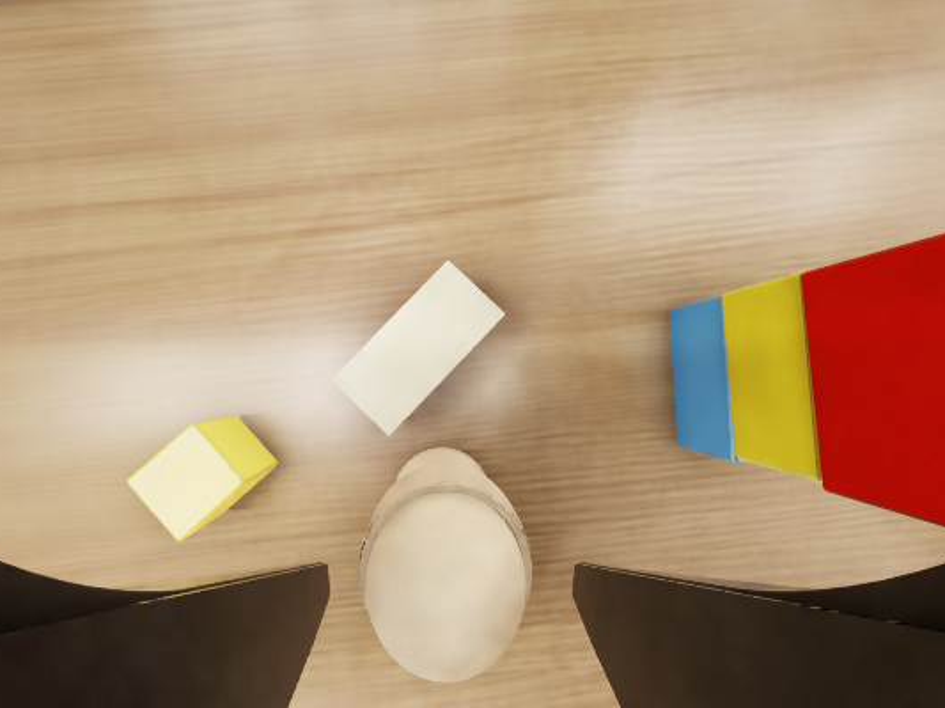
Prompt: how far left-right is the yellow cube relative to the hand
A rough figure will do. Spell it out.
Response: left by three inches

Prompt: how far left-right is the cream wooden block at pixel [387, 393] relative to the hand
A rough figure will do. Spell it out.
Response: left by one inch

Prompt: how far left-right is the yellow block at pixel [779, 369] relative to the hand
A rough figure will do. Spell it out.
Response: right by four inches

